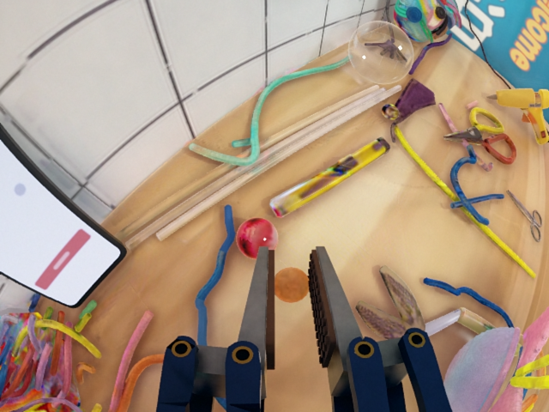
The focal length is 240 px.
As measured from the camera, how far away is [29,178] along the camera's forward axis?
8.7cm

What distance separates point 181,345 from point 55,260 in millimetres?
137

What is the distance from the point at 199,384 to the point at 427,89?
36.9 centimetres

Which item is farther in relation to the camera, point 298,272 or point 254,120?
point 254,120

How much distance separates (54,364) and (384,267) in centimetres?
29.1

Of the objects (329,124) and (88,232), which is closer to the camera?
(88,232)

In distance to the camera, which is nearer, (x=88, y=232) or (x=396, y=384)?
(x=396, y=384)

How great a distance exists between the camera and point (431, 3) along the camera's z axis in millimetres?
239

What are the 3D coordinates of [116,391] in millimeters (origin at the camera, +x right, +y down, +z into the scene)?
(-118, 139, 118)

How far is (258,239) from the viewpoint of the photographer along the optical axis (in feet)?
0.505

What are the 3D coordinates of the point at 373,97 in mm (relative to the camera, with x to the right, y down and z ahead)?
(112, -123, 244)

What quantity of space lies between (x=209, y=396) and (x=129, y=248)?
144 mm

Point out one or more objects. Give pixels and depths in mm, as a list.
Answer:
- small orange disc (286, 281): 118 mm
- glue stick (214, 174): 196 mm
- mint green pipe cleaner (198, 148): 199 mm
- wavy blue strand (437, 284): 162 mm

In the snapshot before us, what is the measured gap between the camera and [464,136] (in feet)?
0.744

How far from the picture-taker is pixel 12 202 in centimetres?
8.2

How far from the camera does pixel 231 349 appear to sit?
0.061m

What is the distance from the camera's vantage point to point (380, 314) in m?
0.153

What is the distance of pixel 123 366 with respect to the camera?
13.0cm
